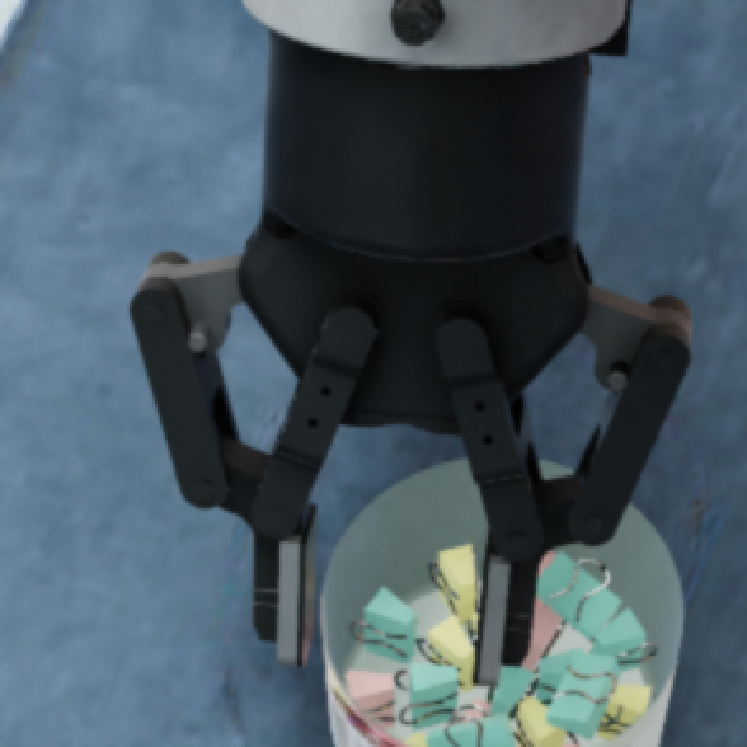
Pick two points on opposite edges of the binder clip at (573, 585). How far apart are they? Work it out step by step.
Physical size: about 2.2 cm
Edges: (549, 565), (612, 616)
Size in the image = sqrt((612 - 549)^2 + (616 - 565)^2) = 81 px
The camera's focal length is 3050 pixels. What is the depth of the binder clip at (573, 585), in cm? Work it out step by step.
Depth = focal length * physical size / size in the image = 3050 * 2.2 / 81 = 82.8 cm
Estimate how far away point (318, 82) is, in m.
0.678
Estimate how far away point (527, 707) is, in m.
0.795
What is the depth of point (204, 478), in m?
0.750
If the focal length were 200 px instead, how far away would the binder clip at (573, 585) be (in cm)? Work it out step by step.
Depth = focal length * physical size / size in the image = 200 * 2.2 / 81 = 5.4 cm
